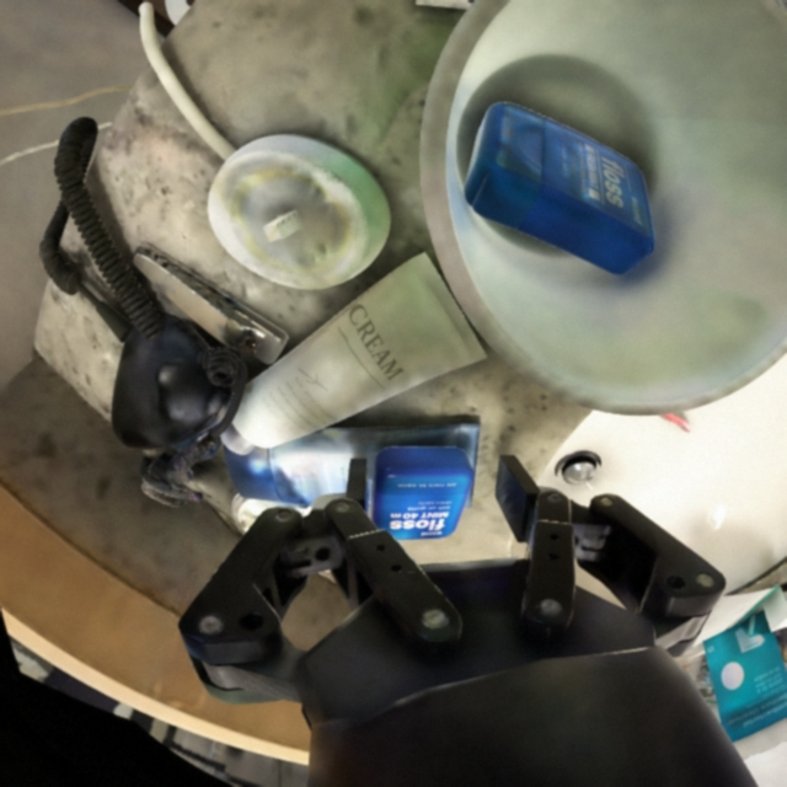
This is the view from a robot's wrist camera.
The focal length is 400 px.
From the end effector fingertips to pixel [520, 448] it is 4.4 cm.
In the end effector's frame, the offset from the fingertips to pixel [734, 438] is 33.9 cm to the right, 4.7 cm down and 11.3 cm forward.
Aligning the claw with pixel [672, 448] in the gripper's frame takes 27.0 cm to the right and 6.3 cm down.
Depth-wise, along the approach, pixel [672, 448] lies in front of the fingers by 14.1 cm.
